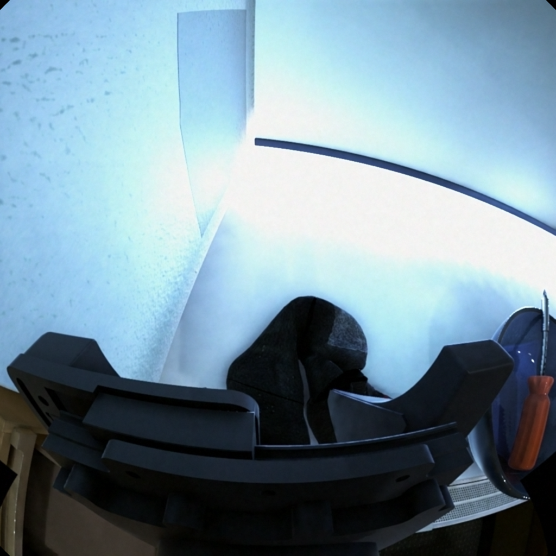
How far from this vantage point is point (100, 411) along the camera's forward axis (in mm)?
34

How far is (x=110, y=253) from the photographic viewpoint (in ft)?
0.398

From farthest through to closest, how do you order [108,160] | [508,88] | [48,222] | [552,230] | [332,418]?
[552,230] > [508,88] > [332,418] > [108,160] > [48,222]

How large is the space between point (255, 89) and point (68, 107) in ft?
0.840

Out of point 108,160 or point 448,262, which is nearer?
point 108,160

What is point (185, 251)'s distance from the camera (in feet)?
0.730

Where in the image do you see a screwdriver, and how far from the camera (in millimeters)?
[528, 447], 127 millimeters

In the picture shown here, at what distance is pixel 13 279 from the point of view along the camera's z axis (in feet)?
0.203

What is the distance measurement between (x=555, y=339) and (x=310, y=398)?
28.4 cm

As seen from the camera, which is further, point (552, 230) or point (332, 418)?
point (552, 230)

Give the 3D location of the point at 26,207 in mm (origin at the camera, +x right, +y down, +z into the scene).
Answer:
(-90, -25, 62)

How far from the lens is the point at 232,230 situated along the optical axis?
0.297 meters

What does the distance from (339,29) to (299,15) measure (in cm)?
4.3

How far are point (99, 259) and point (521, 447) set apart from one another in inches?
13.94

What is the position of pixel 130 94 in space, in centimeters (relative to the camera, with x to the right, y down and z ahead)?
(-7.5, -9.3, 9.8)

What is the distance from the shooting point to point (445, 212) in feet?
1.135

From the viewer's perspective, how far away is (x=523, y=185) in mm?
258

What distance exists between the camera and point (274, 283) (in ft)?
0.856
